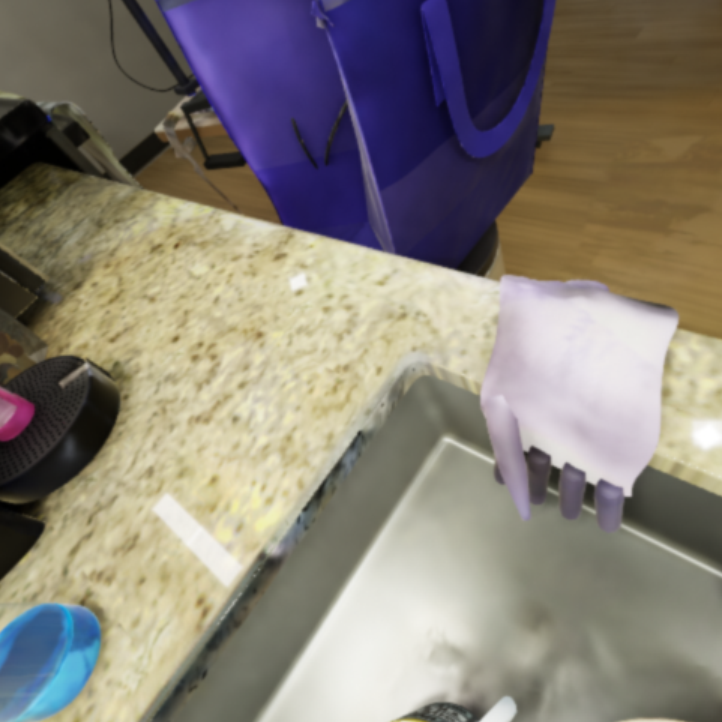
distance from camera to the blue oval disc at pixel column 51, row 646?
(a) 37.2 centimeters (b) 24.9 centimeters
=> b
Please tell me the depth of the rubber glove at pixel column 556, row 364 as seen from the camera.
(a) 33.2 centimeters (b) 66.3 centimeters (c) 46.9 centimeters (d) 23.5 centimeters
=> d
The blue oval disc at pixel column 51, row 646 to pixel column 515, row 497, how far?
(a) 13.9 centimeters (b) 27.9 centimeters (c) 56.0 centimeters
=> b
How far off is pixel column 580, row 99 from whoever took this picture?
(a) 191.2 centimeters (b) 104.6 centimeters
=> a
From pixel column 15, row 302, how far is the rubber glove at pixel column 556, row 364?
(a) 34.5 centimeters (b) 56.4 centimeters (c) 21.1 centimeters
=> b
What's the distance to pixel column 515, row 497 from the camera position?
(a) 11.2 centimeters (b) 16.7 centimeters (c) 25.0 centimeters
=> c
How far does the camera sit from pixel column 668, row 446?
(a) 27.5 centimeters (b) 39.3 centimeters (c) 56.3 centimeters (d) 19.2 centimeters
=> d
